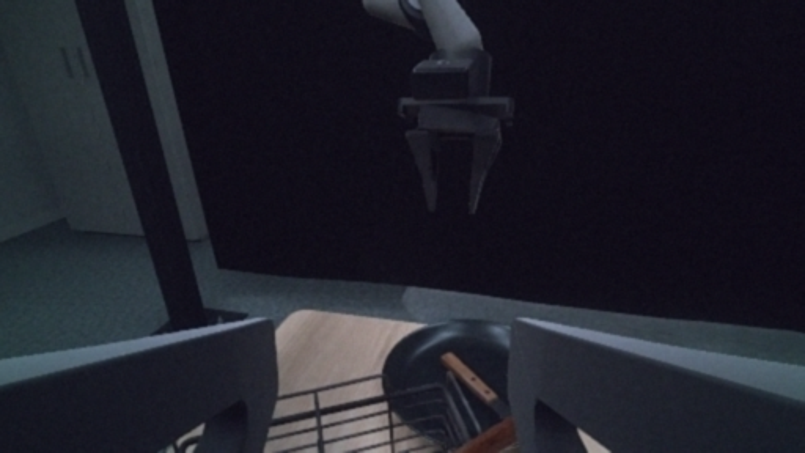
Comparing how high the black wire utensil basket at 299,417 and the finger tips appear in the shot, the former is lower.
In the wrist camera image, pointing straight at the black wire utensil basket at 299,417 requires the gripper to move down.
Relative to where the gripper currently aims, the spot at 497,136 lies 83 mm right and 23 mm up.
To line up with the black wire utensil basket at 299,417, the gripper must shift left.
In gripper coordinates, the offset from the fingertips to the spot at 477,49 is 67 mm right, 96 mm up and 343 mm forward.
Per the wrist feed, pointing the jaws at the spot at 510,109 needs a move up.
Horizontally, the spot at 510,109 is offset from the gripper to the right.
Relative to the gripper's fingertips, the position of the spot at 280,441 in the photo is lower.
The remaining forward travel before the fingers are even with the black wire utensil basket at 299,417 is 216 mm.
